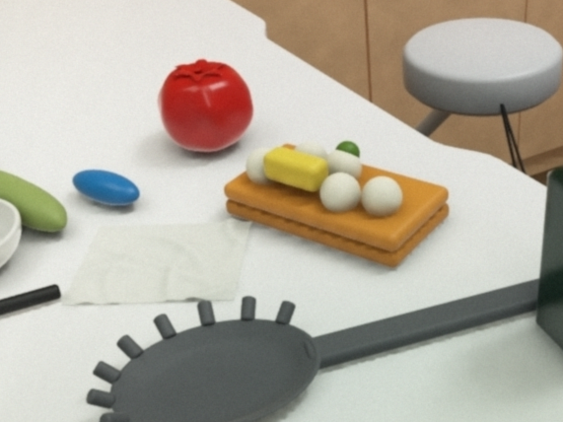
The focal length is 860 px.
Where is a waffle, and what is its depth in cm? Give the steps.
Location: (307, 189)
Endpoints: (245, 162), (437, 226)
Apparent size = sqrt((437 - 245)^2 + (226 - 162)^2) = 202 px
Real size ≈ 15.6 cm
Depth = focal length * real size / apparent size = 860 * 15.6 / 202 = 66.4 cm
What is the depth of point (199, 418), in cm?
50.4
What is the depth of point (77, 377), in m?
0.541
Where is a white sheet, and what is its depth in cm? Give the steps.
Location: (189, 254)
Endpoints: (80, 264), (243, 258)
Apparent size = sqrt((243 - 80)^2 + (264 - 258)^2) = 163 px
Real size ≈ 12.1 cm
Depth = focal length * real size / apparent size = 860 * 12.1 / 163 = 63.8 cm
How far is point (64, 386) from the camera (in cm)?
53.5
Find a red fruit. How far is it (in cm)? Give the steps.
Location: (195, 121)
Endpoints: (160, 117), (250, 93)
Apparent size = sqrt((250 - 160)^2 + (117 - 93)^2) = 93 px
Real size ≈ 8.0 cm
Depth = focal length * real size / apparent size = 860 * 8.0 / 93 = 74.0 cm
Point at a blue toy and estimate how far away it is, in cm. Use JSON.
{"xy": [119, 189], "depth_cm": 68.7}
